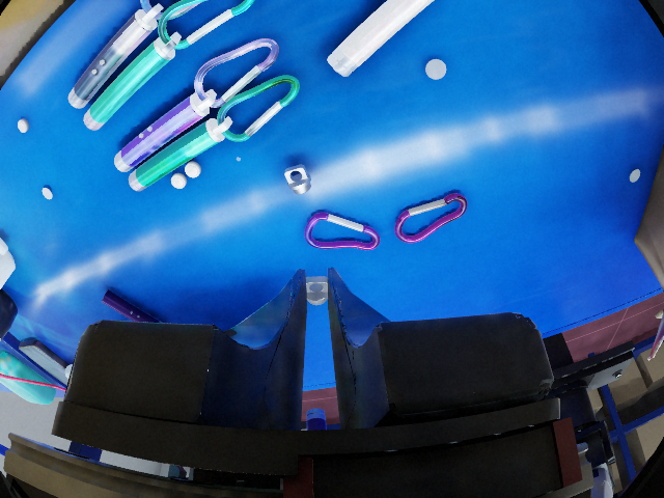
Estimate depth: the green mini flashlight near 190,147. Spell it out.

one hundred fifty-three millimetres

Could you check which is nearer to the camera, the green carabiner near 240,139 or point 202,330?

point 202,330

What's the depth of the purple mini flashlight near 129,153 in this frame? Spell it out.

one hundred fifty-four millimetres

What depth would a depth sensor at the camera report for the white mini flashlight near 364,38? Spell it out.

one hundred twenty millimetres

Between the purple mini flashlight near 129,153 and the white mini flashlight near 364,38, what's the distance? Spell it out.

one hundred thirty millimetres

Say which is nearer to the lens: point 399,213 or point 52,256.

point 399,213

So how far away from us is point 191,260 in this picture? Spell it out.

two hundred twenty-four millimetres

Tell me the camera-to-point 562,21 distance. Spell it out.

one hundred thirteen millimetres

